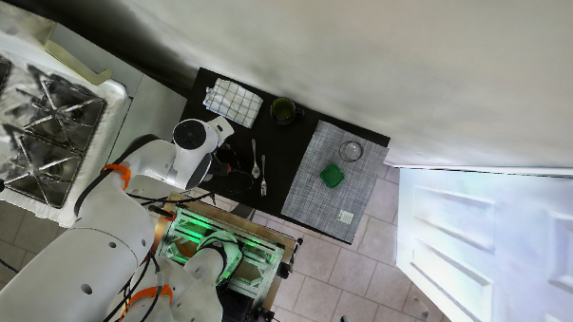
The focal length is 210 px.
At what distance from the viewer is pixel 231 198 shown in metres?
0.944

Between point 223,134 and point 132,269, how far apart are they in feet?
1.304

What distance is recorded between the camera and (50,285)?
0.782ft

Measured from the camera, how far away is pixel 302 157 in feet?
3.061

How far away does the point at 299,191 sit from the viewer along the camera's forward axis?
0.930 meters

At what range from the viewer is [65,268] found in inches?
9.94

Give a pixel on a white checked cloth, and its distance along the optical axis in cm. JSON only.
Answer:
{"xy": [227, 93], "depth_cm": 92.4}

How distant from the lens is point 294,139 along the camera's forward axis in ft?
3.068

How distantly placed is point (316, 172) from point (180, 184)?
0.567 m

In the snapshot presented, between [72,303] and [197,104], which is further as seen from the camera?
[197,104]

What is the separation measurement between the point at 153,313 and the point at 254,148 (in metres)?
0.632

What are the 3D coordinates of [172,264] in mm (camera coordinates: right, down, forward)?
(-296, 272, 568)

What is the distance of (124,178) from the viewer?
42.6cm

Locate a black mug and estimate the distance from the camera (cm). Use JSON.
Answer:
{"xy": [283, 113], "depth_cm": 92.9}

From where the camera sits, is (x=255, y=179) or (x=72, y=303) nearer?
(x=72, y=303)

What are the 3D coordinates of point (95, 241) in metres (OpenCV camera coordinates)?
(-0.248, 0.105, 0.285)

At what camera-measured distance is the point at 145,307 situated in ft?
1.454

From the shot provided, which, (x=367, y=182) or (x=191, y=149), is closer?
(x=191, y=149)

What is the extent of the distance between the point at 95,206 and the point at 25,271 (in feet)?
0.335

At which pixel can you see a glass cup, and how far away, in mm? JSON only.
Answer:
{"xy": [353, 154], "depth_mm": 913}
